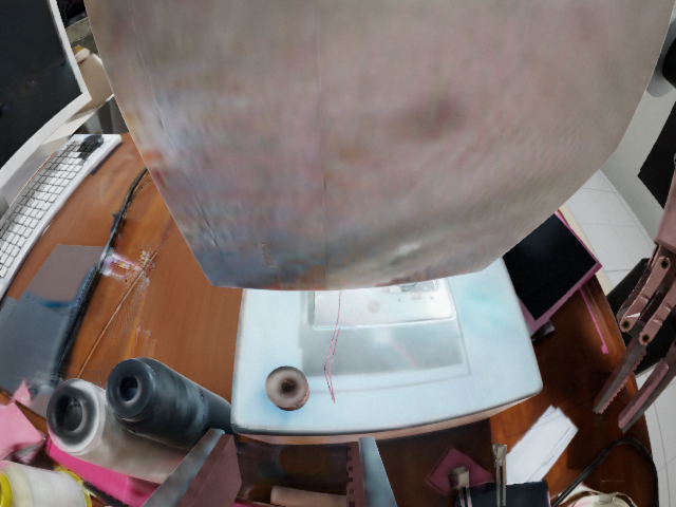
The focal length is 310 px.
In the gripper frame, the metal clip seen at <499, 452>'s up/down displacement from the approach line is 9 centimeters down.
In the gripper frame, the white paper slips's up/down displacement from the approach line is 10 centimeters down.
In the gripper frame, the surface at <410, 320>'s up/down displacement from the approach line is 2 centimeters up.
In the gripper frame, the surface at <329, 305>'s up/down displacement from the approach line is 3 centimeters up.
In the gripper frame, the surface at <306, 293>'s up/down displacement from the approach line is 4 centimeters up.
As far as I can tell, the metal clip seen at <499, 452> is 17 centimeters from the camera.
